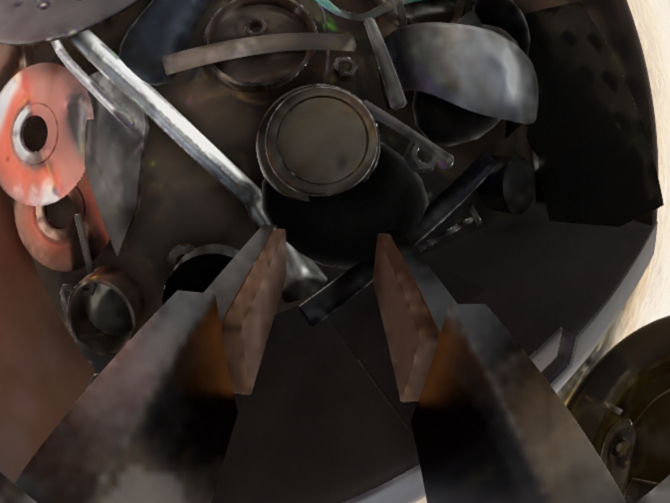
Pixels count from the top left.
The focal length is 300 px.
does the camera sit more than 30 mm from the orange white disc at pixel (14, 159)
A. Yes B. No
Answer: A
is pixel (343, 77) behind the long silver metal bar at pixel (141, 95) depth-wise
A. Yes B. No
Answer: A
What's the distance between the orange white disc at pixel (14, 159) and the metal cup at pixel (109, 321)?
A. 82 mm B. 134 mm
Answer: A
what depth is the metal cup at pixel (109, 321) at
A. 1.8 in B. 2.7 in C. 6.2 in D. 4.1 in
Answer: D
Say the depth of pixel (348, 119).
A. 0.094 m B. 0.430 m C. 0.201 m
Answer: A
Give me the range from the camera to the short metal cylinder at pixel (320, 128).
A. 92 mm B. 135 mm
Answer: A
